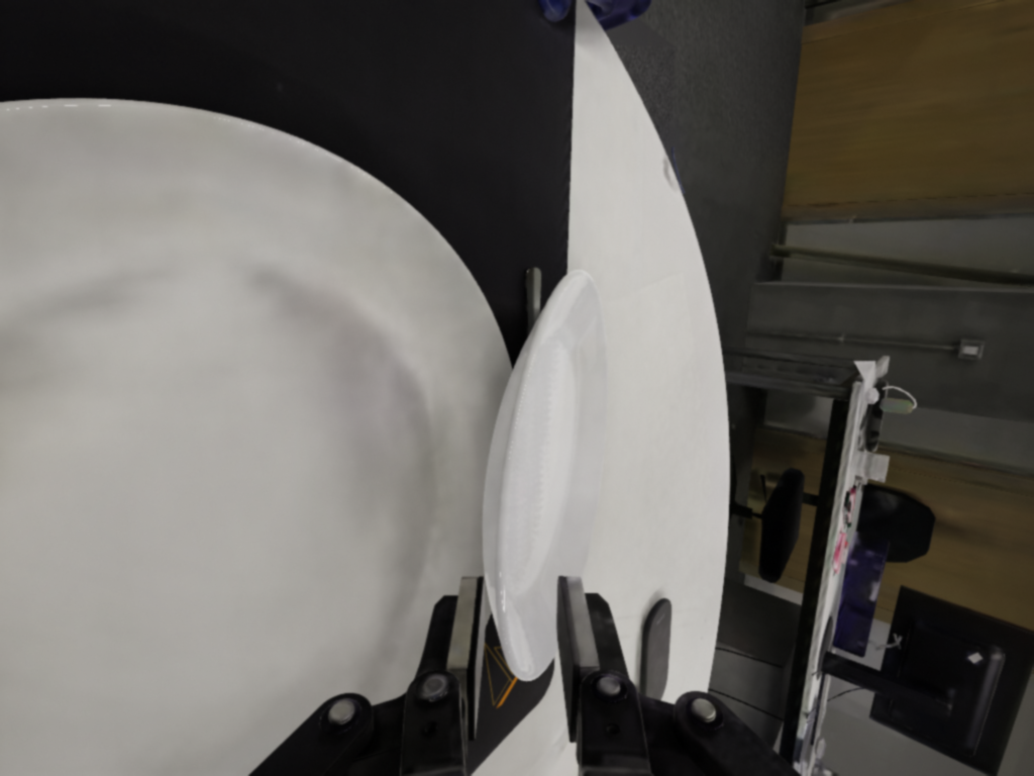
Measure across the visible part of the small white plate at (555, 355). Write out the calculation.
True size: about 16.3 cm
Opposite edges: (515, 675), (573, 270)
Apparent size = sqrt((573 - 515)^2 + (675 - 270)^2) = 409 px
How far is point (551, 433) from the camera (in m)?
0.28
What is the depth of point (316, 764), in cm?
9.7
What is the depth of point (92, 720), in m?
0.14
